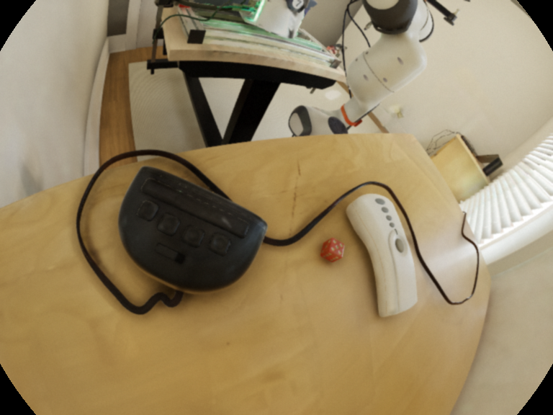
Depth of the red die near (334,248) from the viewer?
The camera is 181 millimetres from the red die near (334,248).
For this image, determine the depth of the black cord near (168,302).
The camera is 120 millimetres from the black cord near (168,302).
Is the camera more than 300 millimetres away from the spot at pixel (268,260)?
No
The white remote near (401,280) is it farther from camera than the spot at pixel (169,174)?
Yes
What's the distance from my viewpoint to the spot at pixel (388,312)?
The depth is 171 millimetres.
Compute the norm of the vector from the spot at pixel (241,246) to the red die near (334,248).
Around 92 millimetres.
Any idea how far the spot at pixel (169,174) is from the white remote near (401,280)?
Straight line: 210 millimetres.
